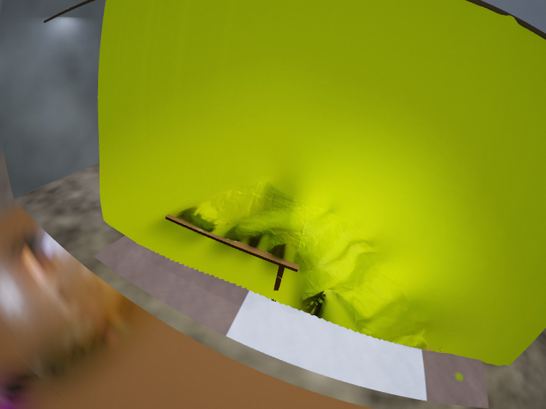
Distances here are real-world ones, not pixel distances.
Compute the norm of the vector from pixel 513,127 to pixel 459,257.
Roughly 0.589 meters in a straight line.
Pixel 118,118 is how far from the camera?
About 1.377 meters from the camera.
What's the depth of pixel 513,127 in this frame?
The depth is 0.674 meters.
From where this photo was taken, how far away is pixel 319,49?
That's 0.864 meters.
Okay, pixel 235,102 versus pixel 437,155: which one's closer to the camera?
Pixel 437,155 is closer.
Would you say pixel 459,257 sits under 0.5 meters away from the camera? Answer yes or no.
no
Estimate the distance between the camera and pixel 342,182.
Roughly 1.076 meters.
